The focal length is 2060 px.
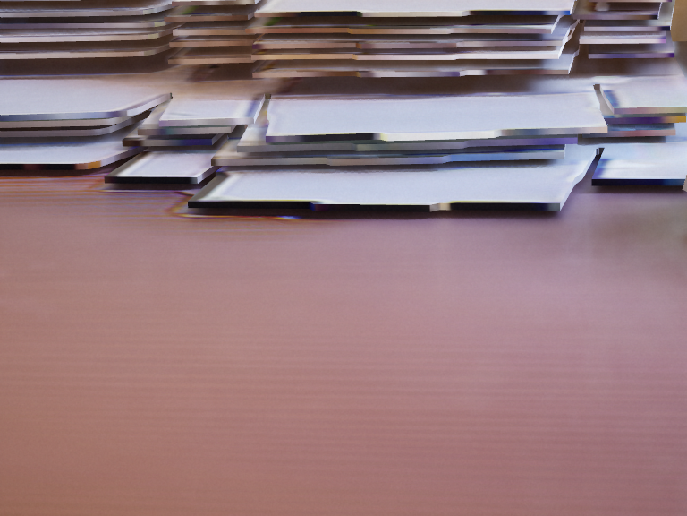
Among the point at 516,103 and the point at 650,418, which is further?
the point at 516,103

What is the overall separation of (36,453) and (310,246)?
11.8cm

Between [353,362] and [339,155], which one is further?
[339,155]

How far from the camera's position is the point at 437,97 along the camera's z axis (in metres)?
0.487

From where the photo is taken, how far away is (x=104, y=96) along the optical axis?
0.507 meters

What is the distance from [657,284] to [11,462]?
127 millimetres

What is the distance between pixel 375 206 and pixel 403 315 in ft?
0.239

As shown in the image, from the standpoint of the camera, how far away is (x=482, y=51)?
0.488 meters

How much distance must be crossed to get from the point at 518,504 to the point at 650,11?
271mm

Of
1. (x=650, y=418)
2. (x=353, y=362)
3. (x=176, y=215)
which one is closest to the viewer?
(x=650, y=418)

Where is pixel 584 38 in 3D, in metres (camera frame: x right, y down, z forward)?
(0.059, -0.054, 0.503)

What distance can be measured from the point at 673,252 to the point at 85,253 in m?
0.112

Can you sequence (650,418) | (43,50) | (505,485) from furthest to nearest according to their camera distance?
1. (43,50)
2. (650,418)
3. (505,485)

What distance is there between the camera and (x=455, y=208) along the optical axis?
1.357 feet

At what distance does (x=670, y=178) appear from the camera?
427 millimetres

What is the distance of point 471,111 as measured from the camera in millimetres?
467

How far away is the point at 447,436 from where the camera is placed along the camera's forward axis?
28.5cm

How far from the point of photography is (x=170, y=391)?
31.1 centimetres

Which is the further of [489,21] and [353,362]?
[489,21]

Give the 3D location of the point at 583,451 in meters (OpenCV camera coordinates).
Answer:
(0.032, 0.026, 0.277)

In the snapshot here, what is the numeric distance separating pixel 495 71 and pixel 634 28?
0.043 m

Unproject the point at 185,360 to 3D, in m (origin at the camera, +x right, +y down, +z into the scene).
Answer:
(-0.025, 0.016, 0.326)

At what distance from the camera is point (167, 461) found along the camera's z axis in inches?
11.04
